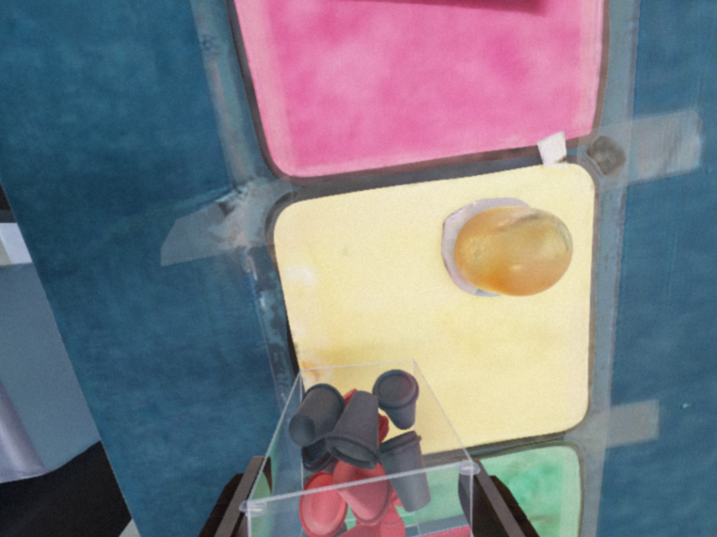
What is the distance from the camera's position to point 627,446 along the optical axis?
10.51 inches

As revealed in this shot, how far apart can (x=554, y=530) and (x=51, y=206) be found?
60.9cm

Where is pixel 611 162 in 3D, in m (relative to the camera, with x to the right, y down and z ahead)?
(0.222, -0.093, 0.205)

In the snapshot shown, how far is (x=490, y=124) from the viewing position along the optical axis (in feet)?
0.63

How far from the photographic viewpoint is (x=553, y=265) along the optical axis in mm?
156

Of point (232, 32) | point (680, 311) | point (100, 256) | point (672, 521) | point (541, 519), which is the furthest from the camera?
point (672, 521)

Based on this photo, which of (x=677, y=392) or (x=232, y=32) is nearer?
(x=232, y=32)

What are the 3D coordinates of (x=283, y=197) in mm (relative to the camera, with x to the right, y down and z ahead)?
(-62, -58, 191)

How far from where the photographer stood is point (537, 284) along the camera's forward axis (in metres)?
0.16

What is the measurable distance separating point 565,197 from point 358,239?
0.19m

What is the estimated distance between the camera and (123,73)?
0.565 feet

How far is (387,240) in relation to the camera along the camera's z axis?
0.667 feet

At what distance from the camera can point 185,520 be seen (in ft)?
0.81

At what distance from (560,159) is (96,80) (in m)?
0.37

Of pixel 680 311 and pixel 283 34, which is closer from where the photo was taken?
pixel 283 34

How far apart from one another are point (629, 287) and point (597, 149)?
140 mm

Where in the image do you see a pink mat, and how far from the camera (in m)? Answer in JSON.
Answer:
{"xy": [515, 81], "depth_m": 0.187}

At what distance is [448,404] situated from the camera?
237 millimetres
